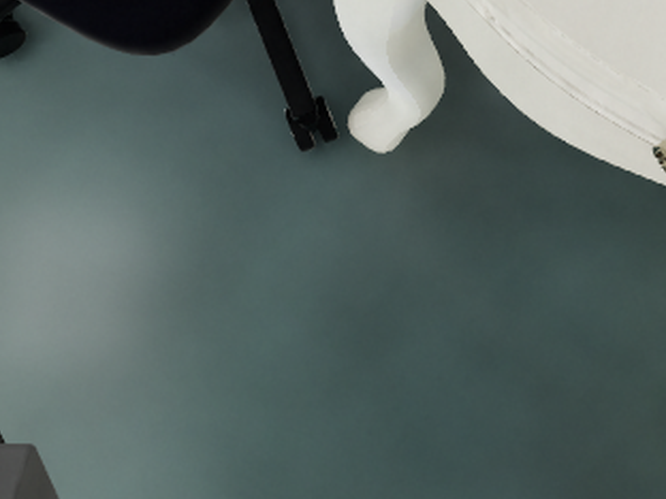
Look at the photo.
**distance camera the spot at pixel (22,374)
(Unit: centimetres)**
138.6 cm

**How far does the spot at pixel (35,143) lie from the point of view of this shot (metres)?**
1.415 m

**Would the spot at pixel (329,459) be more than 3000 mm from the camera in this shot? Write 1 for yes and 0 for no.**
0

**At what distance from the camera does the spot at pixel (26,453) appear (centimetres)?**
8.7 cm

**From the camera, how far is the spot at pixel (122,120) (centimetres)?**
140.6 cm

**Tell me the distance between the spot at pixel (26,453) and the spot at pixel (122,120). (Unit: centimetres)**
134.9 cm

